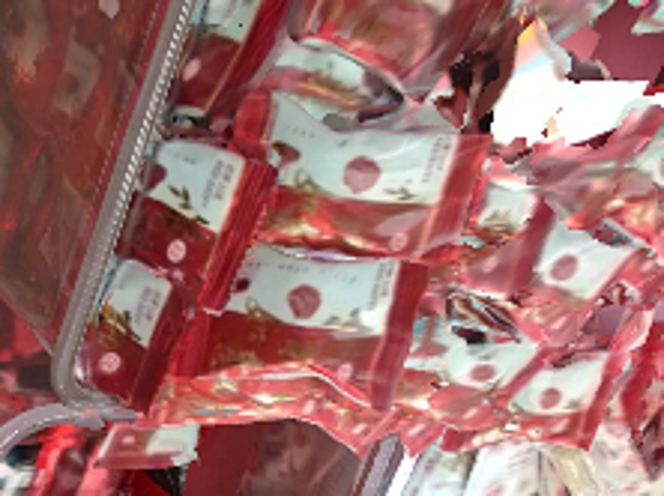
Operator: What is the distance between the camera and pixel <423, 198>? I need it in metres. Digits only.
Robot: 0.288
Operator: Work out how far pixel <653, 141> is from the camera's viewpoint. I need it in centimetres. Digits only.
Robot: 32.2
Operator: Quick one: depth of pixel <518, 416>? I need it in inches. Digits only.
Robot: 14.2
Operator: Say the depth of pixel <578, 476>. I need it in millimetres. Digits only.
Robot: 459
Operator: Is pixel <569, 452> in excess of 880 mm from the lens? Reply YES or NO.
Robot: NO
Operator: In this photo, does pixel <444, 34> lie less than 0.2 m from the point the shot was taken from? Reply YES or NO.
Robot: NO
